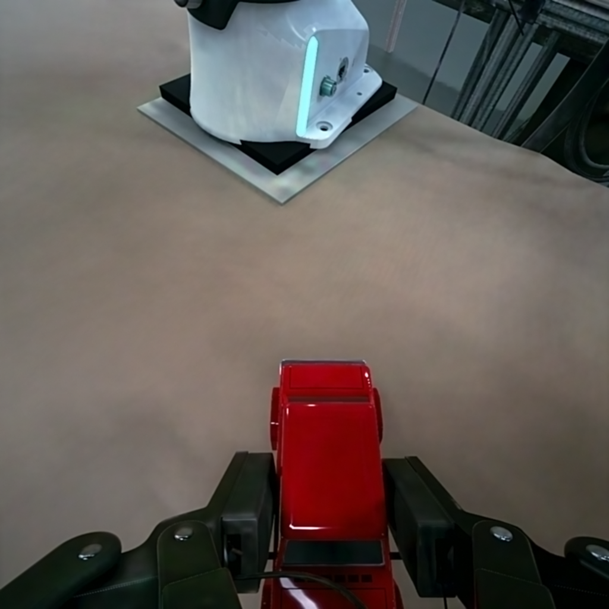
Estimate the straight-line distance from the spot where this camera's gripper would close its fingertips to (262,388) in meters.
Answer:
0.089

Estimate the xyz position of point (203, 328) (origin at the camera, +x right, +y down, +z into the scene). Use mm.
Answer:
(-71, 17, 238)

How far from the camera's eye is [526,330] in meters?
0.261

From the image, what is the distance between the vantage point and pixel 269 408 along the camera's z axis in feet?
0.702

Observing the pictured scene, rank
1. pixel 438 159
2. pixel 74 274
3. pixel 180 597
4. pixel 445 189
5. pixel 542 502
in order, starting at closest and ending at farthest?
1. pixel 180 597
2. pixel 542 502
3. pixel 74 274
4. pixel 445 189
5. pixel 438 159

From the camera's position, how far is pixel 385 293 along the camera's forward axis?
0.876ft

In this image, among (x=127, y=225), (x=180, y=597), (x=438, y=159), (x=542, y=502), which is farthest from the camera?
(x=438, y=159)

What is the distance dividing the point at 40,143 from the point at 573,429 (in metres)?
0.495

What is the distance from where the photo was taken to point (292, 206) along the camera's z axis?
30.6cm

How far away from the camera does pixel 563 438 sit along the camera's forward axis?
0.221m

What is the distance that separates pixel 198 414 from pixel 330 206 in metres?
0.208

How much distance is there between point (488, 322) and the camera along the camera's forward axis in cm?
26.2

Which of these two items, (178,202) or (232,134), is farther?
(232,134)

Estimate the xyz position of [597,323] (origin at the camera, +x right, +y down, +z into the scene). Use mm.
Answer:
(232, 15, 270)

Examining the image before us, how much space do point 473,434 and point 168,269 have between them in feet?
0.796

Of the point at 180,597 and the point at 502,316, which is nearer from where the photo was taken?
the point at 180,597

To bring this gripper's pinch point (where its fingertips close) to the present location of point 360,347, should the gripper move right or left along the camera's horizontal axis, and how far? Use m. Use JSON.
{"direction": "right", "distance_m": 0.030}

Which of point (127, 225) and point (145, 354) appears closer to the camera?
point (145, 354)

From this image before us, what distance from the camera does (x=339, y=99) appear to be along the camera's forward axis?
363mm

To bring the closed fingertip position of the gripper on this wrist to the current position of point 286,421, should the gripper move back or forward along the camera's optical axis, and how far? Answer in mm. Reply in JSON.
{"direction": "back", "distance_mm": 19}

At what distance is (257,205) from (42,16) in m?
0.436

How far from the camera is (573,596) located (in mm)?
69

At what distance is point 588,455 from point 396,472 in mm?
178

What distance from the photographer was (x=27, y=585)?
6.4 centimetres

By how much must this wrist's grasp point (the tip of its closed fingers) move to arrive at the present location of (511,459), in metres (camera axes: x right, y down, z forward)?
(0.120, 0.026, 0.071)

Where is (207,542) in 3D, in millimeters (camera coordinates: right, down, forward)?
(-22, 54, 77)

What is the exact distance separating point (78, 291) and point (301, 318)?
161 mm
